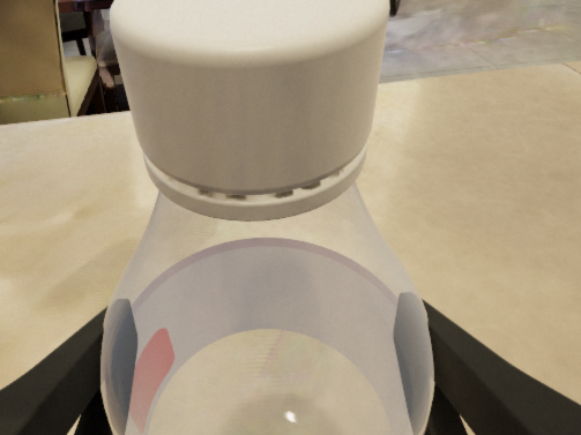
In this photo, of point (x=253, y=1) and point (x=77, y=362), the one closer to the camera is point (x=253, y=1).
Between point (x=318, y=84) and point (x=64, y=405), the greater distance from the camera belongs to point (x=64, y=405).
Point (x=568, y=403) sits 7 cm from the camera.
Point (x=96, y=373) lies at roughly 8 cm from the camera.
Point (x=459, y=365) appears at a camera distance of 8 cm.
